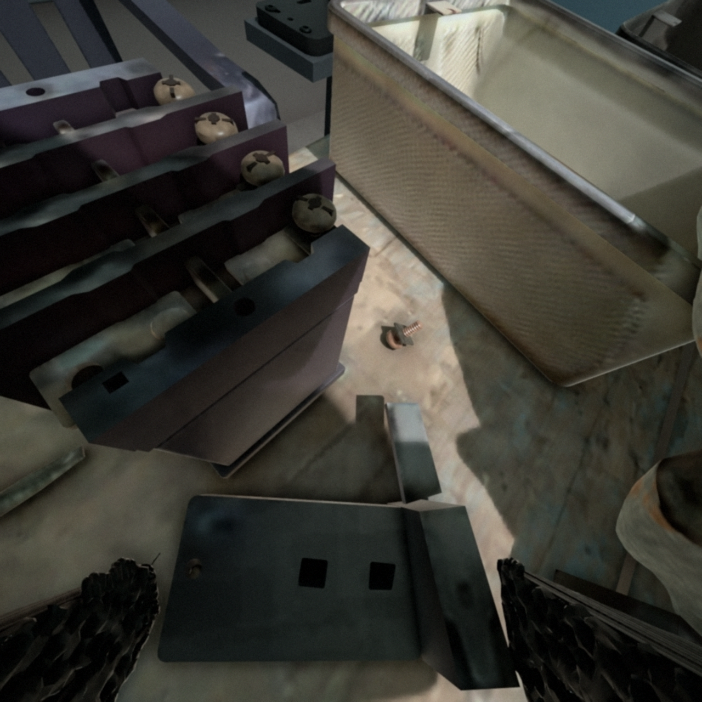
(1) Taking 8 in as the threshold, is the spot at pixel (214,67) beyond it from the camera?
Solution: yes
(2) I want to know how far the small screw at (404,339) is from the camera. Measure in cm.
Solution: 11.7 cm
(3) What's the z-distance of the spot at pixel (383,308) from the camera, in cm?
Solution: 13.4 cm
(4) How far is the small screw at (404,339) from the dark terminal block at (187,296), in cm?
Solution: 8.2 cm
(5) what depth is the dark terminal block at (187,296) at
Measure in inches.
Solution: 2.1 in
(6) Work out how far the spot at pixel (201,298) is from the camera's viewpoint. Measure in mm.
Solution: 55 mm
